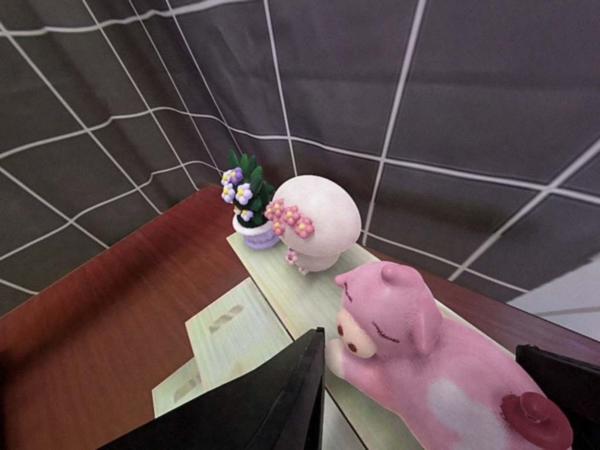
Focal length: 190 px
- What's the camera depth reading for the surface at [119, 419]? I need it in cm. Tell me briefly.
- 20.9 cm.
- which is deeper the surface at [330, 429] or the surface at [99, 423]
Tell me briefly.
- The surface at [99, 423], I'd say.
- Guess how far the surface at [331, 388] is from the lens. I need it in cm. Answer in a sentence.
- I'd estimate 7.6 cm.
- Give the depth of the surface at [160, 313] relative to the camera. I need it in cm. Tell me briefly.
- 29.0 cm from the camera.
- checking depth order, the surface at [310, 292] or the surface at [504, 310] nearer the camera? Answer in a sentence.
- The surface at [310, 292] is in front.
